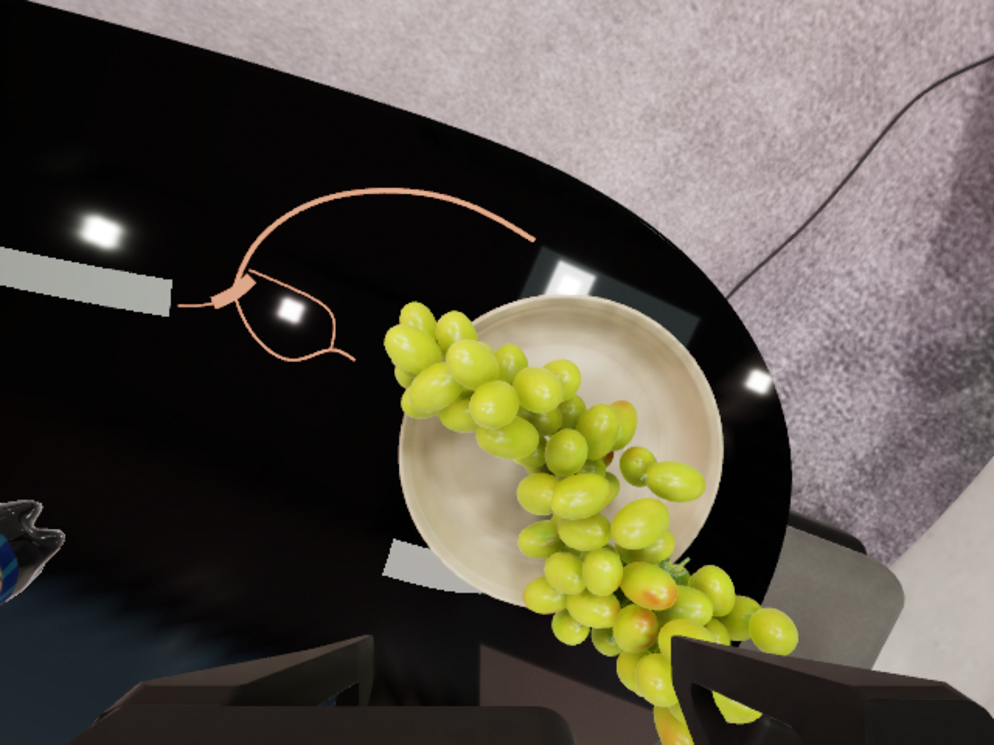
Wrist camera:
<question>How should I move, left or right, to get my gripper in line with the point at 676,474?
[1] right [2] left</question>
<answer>[1] right</answer>
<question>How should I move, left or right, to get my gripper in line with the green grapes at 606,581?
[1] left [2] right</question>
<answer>[2] right</answer>
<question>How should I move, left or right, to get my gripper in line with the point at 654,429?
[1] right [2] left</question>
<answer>[1] right</answer>
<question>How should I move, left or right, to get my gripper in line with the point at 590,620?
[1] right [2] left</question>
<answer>[1] right</answer>
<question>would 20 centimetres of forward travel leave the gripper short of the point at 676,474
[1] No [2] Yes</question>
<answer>[1] No</answer>
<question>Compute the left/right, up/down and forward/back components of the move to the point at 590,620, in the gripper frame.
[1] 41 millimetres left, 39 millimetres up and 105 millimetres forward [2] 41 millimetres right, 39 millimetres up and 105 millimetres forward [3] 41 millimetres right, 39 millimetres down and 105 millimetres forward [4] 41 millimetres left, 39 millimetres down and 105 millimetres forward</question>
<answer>[3] 41 millimetres right, 39 millimetres down and 105 millimetres forward</answer>
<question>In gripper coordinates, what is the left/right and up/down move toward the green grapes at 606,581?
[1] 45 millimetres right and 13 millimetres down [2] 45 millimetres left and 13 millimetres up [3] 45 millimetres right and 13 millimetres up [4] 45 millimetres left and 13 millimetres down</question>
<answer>[1] 45 millimetres right and 13 millimetres down</answer>
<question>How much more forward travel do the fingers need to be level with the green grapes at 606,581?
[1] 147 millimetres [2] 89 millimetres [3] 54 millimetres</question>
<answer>[2] 89 millimetres</answer>
